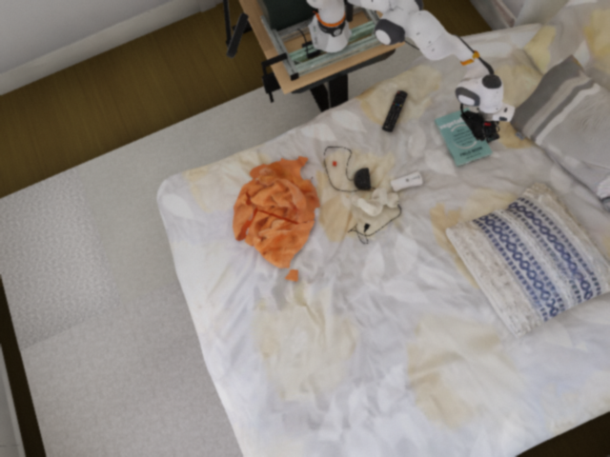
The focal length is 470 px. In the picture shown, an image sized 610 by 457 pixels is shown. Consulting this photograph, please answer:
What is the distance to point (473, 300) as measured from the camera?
6.035 feet

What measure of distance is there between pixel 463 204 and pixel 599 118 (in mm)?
596

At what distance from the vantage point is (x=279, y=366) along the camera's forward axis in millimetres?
1797

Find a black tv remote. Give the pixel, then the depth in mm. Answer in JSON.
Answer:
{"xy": [395, 110], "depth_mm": 2118}

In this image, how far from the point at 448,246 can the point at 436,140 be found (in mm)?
484

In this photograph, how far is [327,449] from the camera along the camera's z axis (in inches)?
66.26

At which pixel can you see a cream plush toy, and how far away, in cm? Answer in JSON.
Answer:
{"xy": [384, 196], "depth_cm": 193.3}

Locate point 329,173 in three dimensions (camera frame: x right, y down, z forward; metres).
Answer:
(0.107, -0.241, 2.071)

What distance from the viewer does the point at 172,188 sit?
82.52 inches

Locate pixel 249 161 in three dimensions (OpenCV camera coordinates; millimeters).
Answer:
(-250, -301, 2111)

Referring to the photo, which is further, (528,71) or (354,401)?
(528,71)

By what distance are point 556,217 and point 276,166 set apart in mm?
1120

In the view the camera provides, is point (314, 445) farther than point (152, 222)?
No

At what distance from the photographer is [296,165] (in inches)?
81.84

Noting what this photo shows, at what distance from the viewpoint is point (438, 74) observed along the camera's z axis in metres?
2.172

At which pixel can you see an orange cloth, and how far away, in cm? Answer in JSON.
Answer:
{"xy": [274, 199], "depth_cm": 187.4}

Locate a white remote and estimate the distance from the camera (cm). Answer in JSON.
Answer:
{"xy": [400, 183], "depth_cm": 200.4}

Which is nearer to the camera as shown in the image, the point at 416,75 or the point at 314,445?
the point at 314,445

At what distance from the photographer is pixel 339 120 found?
2.143 metres

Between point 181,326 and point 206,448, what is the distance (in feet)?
2.082

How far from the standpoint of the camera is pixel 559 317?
177.7cm
